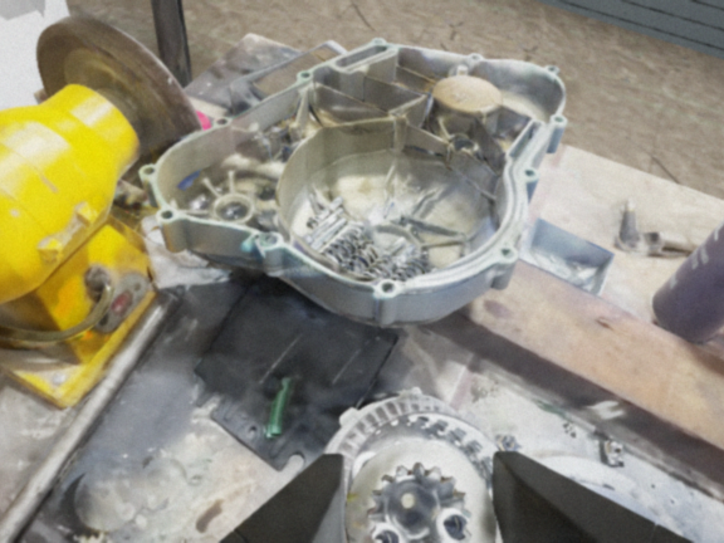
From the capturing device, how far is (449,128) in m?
0.39

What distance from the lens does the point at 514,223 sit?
0.31 m

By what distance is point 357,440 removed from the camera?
0.32 metres

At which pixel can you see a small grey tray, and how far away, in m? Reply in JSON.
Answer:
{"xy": [559, 244], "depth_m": 0.433}

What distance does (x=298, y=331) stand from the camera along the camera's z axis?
0.39 meters

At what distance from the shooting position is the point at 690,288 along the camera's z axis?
38.0 centimetres

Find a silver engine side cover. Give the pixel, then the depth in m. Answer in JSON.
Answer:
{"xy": [342, 118], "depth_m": 0.403}

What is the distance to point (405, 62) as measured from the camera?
433 mm

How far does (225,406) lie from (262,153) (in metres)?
0.17

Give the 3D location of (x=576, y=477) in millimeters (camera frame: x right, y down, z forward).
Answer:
(129, 123, 341)

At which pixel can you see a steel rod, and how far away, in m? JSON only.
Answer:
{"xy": [44, 474], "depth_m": 0.323}

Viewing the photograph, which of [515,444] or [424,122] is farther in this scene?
[424,122]

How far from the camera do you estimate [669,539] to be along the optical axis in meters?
0.07

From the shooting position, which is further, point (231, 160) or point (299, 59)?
point (299, 59)

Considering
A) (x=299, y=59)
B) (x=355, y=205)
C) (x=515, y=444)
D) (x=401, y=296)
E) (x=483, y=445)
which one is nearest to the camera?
(x=401, y=296)

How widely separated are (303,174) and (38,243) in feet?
0.52

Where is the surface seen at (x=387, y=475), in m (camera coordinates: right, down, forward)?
(0.005, 0.039, 0.109)

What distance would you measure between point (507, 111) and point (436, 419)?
0.21m

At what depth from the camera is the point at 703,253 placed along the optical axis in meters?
0.37

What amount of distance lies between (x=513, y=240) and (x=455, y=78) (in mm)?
163
